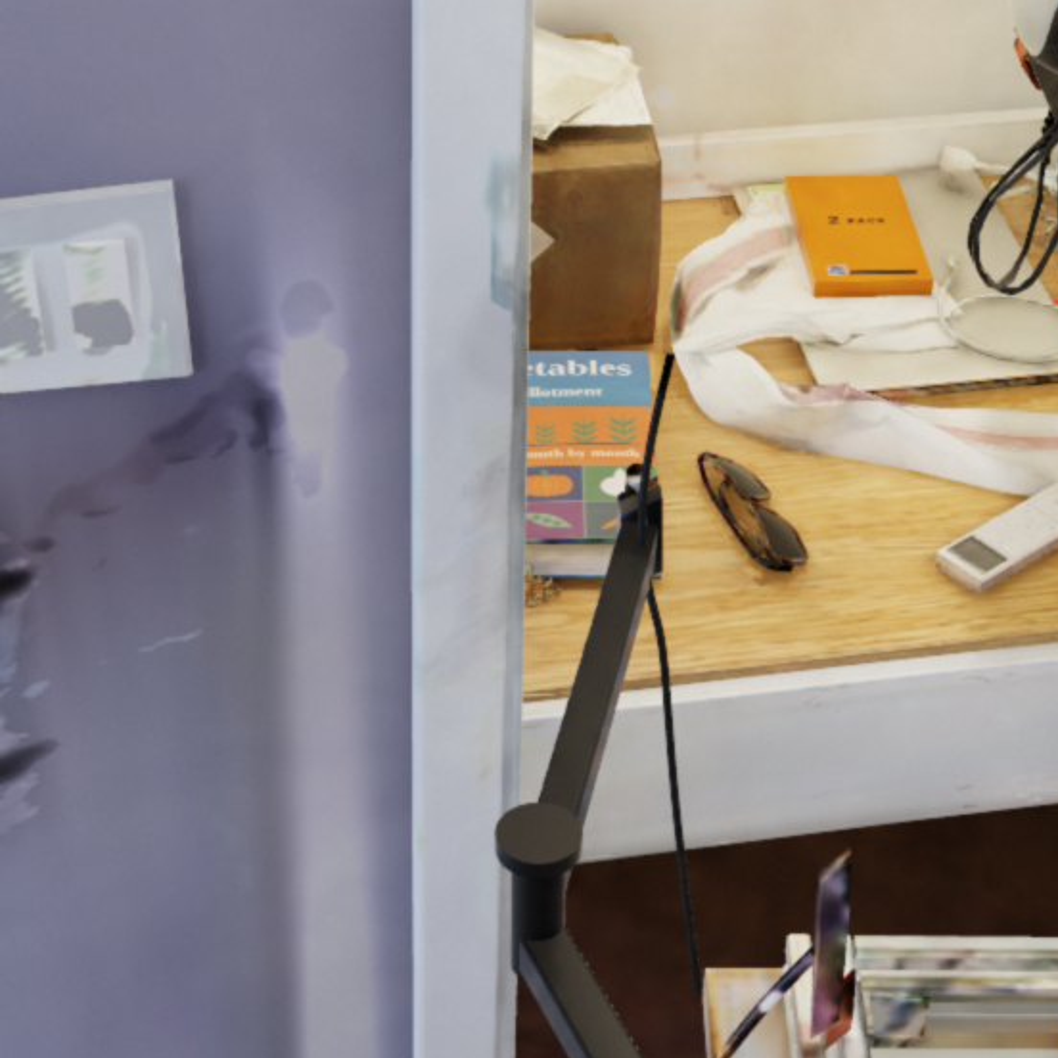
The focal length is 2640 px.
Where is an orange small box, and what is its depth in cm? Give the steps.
Position in the image: (842, 255)
Edge pixels: (797, 237), (917, 234)
Span in pixels = sqrt((917 - 797)^2 + (237 - 234)^2) = 120 px
Real span ≈ 9.9 cm
Depth = focal length * real span / span in pixels = 2640 * 9.9 / 120 = 217.8 cm
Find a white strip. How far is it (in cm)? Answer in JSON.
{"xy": [704, 313], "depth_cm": 205.3}
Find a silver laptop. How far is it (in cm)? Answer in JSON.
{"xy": [947, 365], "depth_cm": 204.9}
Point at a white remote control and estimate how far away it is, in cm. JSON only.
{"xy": [1028, 529], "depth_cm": 189.1}
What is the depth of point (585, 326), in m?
2.061
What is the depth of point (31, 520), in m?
1.450
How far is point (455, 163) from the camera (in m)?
1.340
